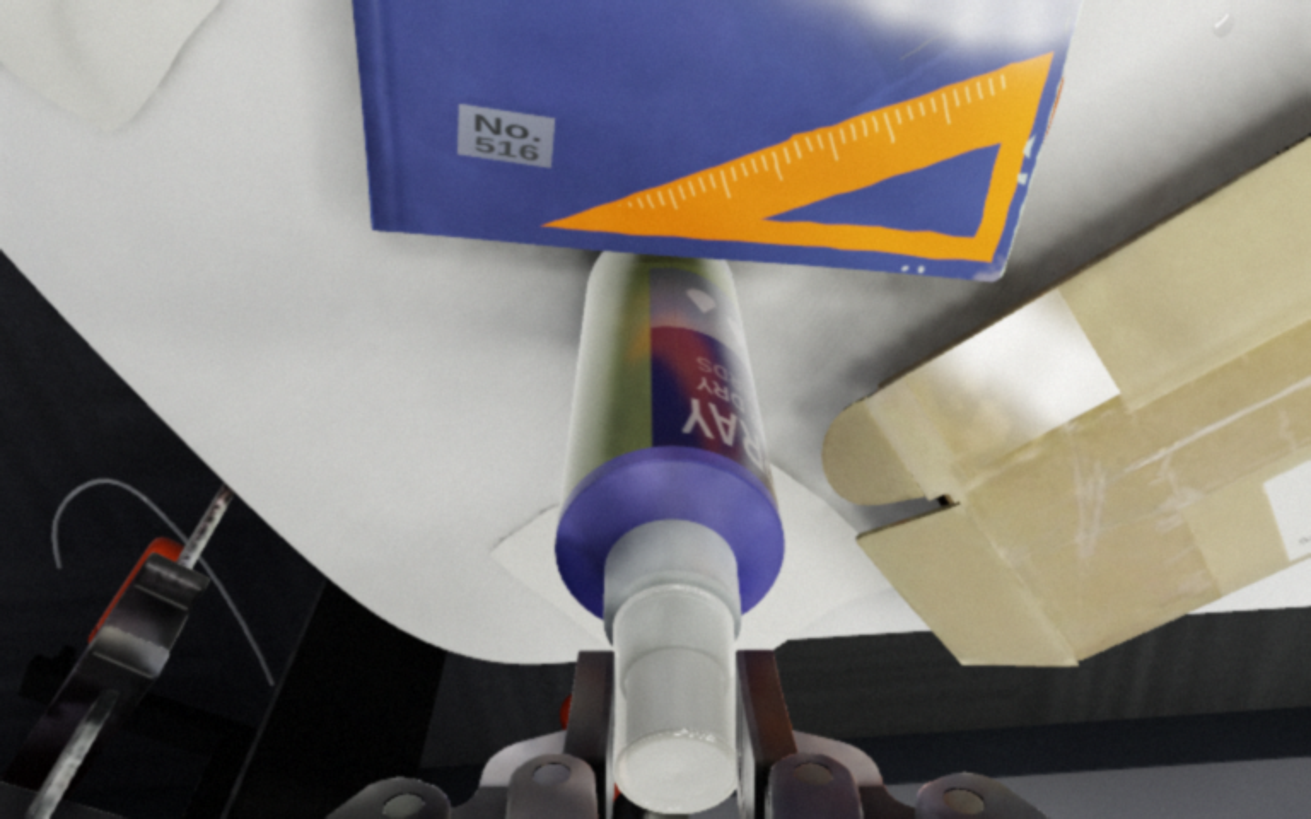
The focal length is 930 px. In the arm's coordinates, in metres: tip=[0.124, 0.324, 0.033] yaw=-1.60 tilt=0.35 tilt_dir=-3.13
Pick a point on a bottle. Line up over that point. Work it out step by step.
Bottle: pixel (637, 521)
Where the gripper would land: (674, 688)
Gap right in the image: about -0.007 m
Gap up in the image: about 0.016 m
Image right, in the arm's axes = (cos(yaw), sin(yaw)) = (cos(-1.60), sin(-1.60)) = (-0.029, -1.000)
Image up, in the arm's axes = (-sin(yaw), cos(yaw)) = (1.000, -0.029)
Move = gap right * image right + gap up * image up = -0.007 * (-0.029, -1.000) + 0.016 * (1.000, -0.029) = (0.016, 0.007) m
Target = tip + move = (0.124, 0.324) + (0.016, 0.007) = (0.140, 0.331) m
Length of the move = sqrt(0.016^2 + 0.007^2) = 0.017 m
Lined up before the move (within 0.02 m)? 0.017 < 0.02, so yes
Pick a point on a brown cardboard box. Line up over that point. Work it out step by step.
Brown cardboard box: pixel (1188, 456)
Where the gripper would land: (674, 688)
Gap right in the image: about 0.160 m
Gap up in the image: about -0.022 m (measured in the arm's xy plane; from this camera angle, the point appears above the landing spot)
Image right, in the arm's axes = (cos(yaw), sin(yaw)) = (cos(-1.60), sin(-1.60)) = (-0.029, -1.000)
Image up, in the arm's axes = (-sin(yaw), cos(yaw)) = (1.000, -0.029)
Move = gap right * image right + gap up * image up = 0.160 * (-0.029, -1.000) + (-0.022) * (1.000, -0.029) = (-0.027, -0.159) m
Target = tip + move = (0.124, 0.324) + (-0.027, -0.159) = (0.097, 0.165) m
Length of the move = sqrt((-0.027)^2 + (-0.159)^2) = 0.161 m
Lined up before the move (within 0.02 m)? 0.161 >= 0.02, so no
